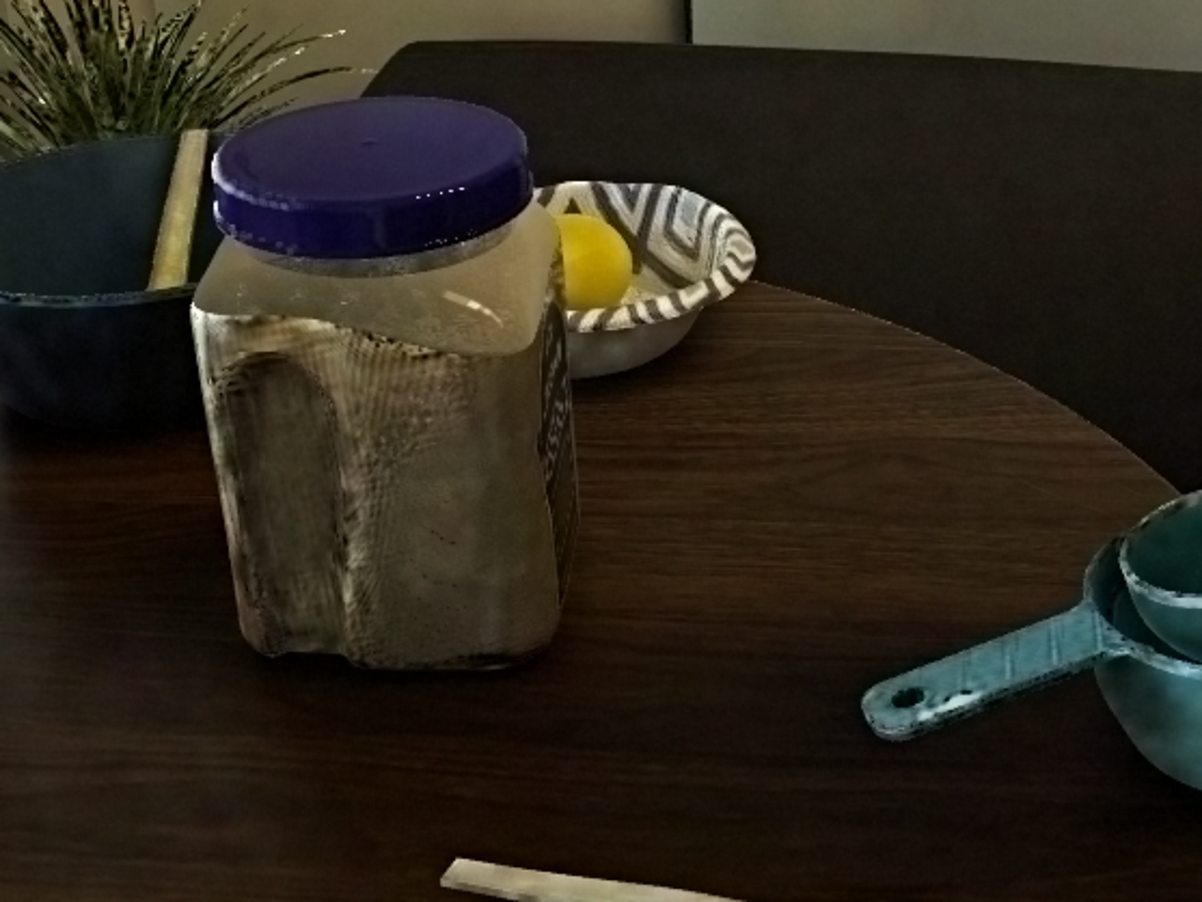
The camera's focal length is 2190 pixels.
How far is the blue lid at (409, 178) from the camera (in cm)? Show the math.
Physical size ≈ 9.1 cm
Edges: (214, 178), (533, 178)
Size in the image = 533 − 214 = 319 px
Distance from the camera = focal length × physical size / size in the image = 2190 × 9.1 / 319 = 62.5 cm
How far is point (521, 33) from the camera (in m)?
2.284
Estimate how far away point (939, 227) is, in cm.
198.2
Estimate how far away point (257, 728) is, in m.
0.660
